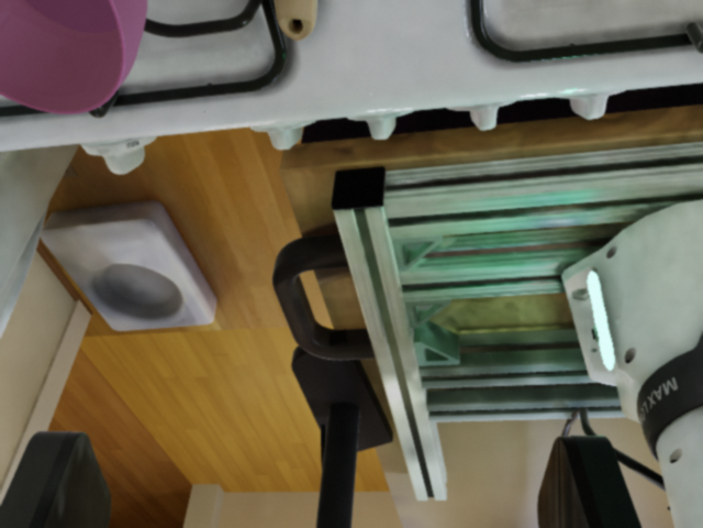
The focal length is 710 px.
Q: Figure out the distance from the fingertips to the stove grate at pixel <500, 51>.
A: 33 centimeters
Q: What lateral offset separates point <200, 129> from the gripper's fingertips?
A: 9 centimeters to the left
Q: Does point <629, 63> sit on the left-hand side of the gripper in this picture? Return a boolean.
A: false
